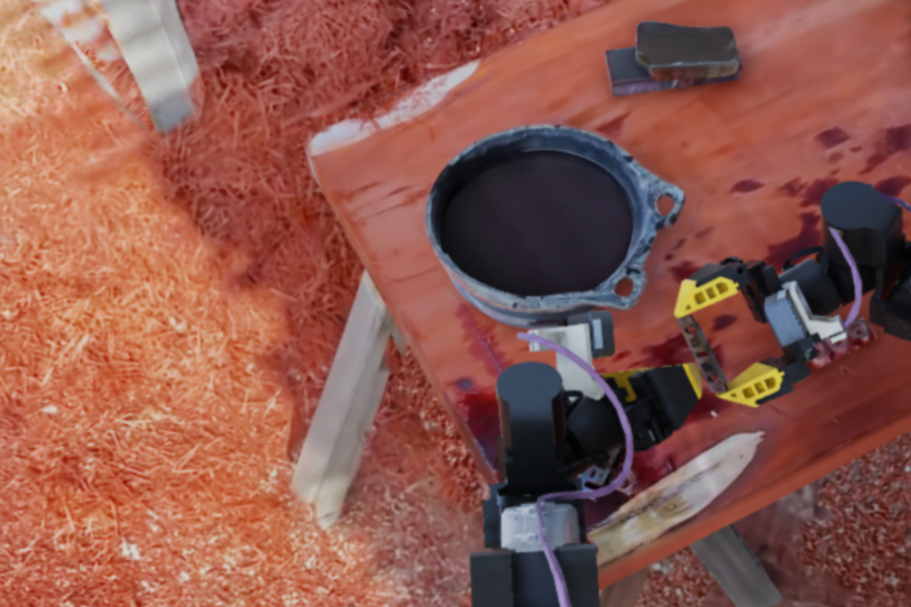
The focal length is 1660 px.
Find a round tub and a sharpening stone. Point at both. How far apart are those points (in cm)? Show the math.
Round tub: at (546, 244), depth ≈ 175.2 cm
Sharpening stone: at (678, 52), depth ≈ 190.0 cm
Offset across the image ≈ 27.1 cm
Depth offset = 190.0 − 175.2 = 14.8 cm
Total distance = √(offset across the image² + depth offset²) = √(27.1² + 14.8²) = 30.9 cm
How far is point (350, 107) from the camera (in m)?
2.601
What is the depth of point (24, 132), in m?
2.891
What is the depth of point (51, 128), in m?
2.894
